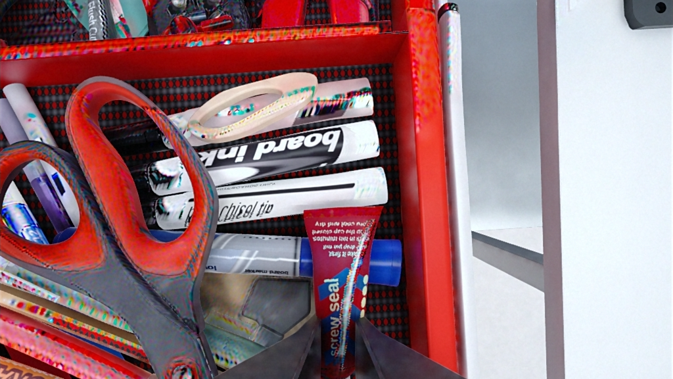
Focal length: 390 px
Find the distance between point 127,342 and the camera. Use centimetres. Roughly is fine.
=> 15 cm
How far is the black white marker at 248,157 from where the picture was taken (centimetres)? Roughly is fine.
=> 15 cm
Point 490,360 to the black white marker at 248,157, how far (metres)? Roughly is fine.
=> 1.19 m
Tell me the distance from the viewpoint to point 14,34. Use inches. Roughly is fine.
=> 8 in
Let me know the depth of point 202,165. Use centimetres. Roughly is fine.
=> 14 cm
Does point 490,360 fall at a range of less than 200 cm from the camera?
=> Yes
